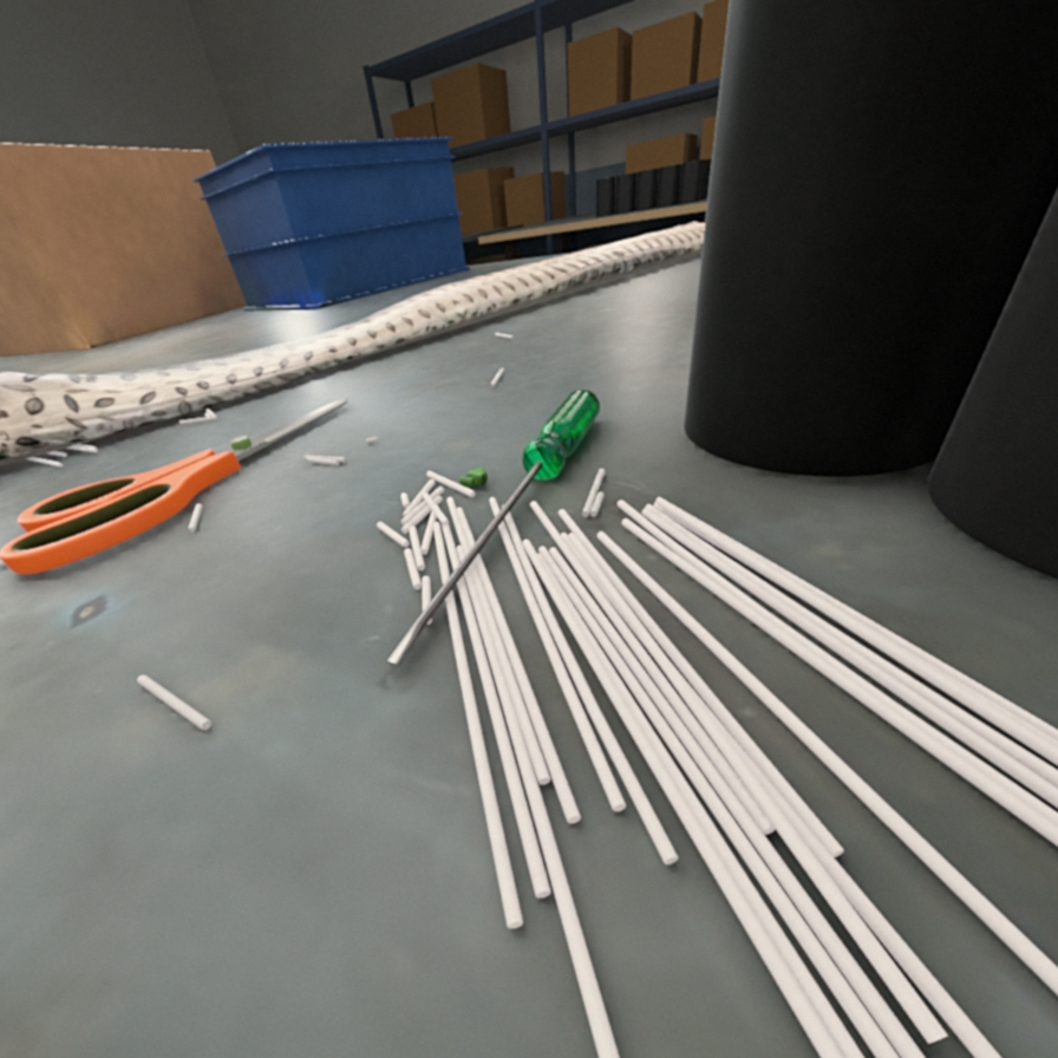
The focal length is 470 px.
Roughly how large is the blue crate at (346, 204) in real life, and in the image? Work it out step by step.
Actual size ≈ 47.1 cm
Opposite edges: (219, 237), (456, 203)
Size in the image = sqrt((456 - 219)^2 + (237 - 203)^2) = 239 px
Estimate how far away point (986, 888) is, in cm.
7.1
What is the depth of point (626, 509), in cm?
16.6
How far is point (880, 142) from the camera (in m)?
0.118
